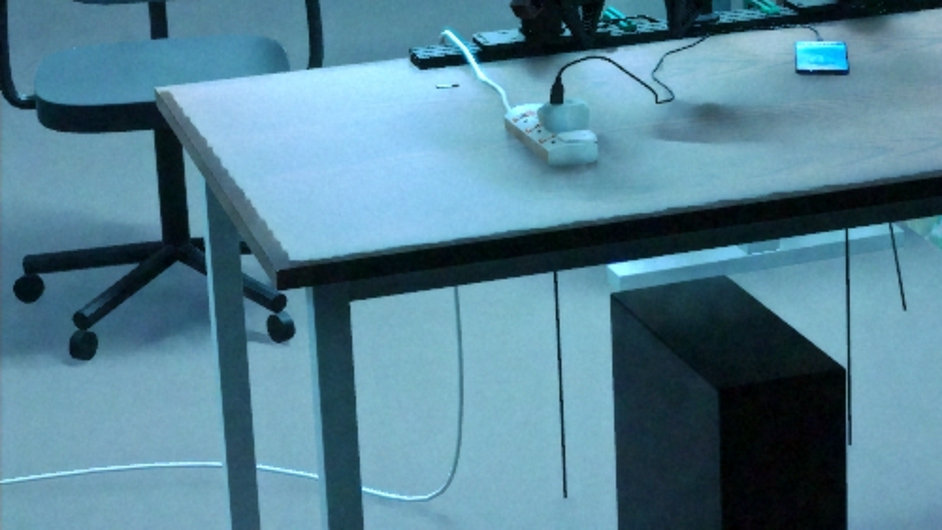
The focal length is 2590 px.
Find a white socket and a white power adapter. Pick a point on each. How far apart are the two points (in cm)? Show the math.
White socket: at (535, 134), depth ≈ 336.2 cm
White power adapter: at (575, 110), depth ≈ 335.1 cm
Difference in the image plane ≈ 6.1 cm
Depth difference = 336.2 − 335.1 = 1.1 cm
Total distance = √(difference in the image plane² + depth difference²) = √(6.1² + 1.1²) = 6.2 cm
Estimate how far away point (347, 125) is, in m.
3.513
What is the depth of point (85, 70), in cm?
493.9
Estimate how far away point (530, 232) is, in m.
3.055
